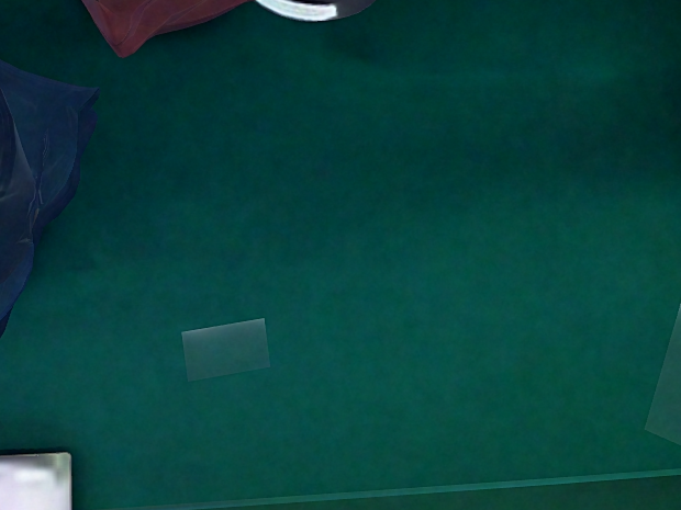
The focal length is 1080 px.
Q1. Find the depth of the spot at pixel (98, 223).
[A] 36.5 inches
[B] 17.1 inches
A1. [B] 17.1 inches

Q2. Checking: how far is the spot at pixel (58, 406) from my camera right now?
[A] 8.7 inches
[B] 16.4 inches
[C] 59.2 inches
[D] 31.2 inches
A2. [B] 16.4 inches

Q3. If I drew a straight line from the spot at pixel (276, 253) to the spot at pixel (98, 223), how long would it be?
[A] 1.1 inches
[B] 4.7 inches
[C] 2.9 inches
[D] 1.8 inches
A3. [C] 2.9 inches

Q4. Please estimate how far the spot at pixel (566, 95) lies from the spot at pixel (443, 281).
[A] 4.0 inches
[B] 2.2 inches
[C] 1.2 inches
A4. [A] 4.0 inches

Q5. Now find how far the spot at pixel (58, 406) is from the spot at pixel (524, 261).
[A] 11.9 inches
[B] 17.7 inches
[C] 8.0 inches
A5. [C] 8.0 inches

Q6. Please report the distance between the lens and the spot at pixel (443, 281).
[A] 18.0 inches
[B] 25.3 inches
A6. [A] 18.0 inches

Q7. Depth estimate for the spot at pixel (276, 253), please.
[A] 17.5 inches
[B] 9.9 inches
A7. [A] 17.5 inches

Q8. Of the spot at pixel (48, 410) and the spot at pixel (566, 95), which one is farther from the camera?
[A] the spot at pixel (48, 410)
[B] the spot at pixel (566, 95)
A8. [B] the spot at pixel (566, 95)

